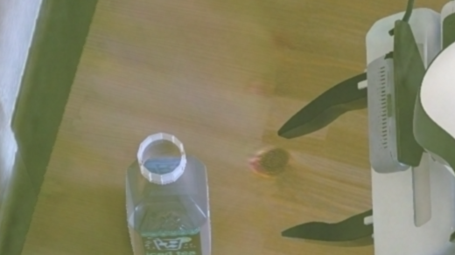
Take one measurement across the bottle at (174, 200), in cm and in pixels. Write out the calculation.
Actual span ~ 6.6 cm
Edges: (126, 203), (208, 198)
Span in pixels = sqrt((208 - 126)**2 + (203 - 198)**2) = 82 px
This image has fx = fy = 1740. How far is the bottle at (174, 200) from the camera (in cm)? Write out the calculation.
Distance = focal length * actual span / span in pixels = 1740 * 6.6 / 82 = 140.0 cm
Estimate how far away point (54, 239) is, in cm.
149.5
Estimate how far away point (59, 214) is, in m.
1.502
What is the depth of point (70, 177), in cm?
151.2
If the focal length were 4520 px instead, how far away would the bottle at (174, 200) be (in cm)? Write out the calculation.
Distance = focal length * actual span / span in pixels = 4520 * 6.6 / 82 = 363.8 cm
